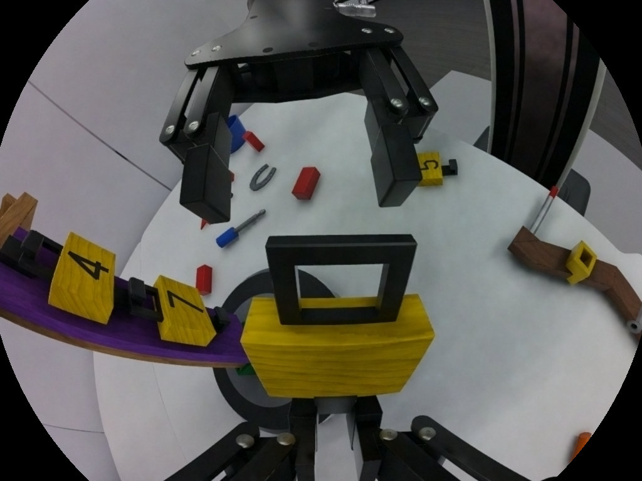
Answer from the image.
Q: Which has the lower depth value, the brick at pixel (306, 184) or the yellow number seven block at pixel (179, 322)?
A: The yellow number seven block.
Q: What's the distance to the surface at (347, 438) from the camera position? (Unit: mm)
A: 145 millimetres.
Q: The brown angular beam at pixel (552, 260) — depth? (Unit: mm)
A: 112 millimetres.
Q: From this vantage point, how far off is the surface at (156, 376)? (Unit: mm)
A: 283 millimetres.
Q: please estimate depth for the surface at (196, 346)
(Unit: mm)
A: 103 millimetres.
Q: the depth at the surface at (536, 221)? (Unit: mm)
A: 131 millimetres.
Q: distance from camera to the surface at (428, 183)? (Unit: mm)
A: 205 millimetres.
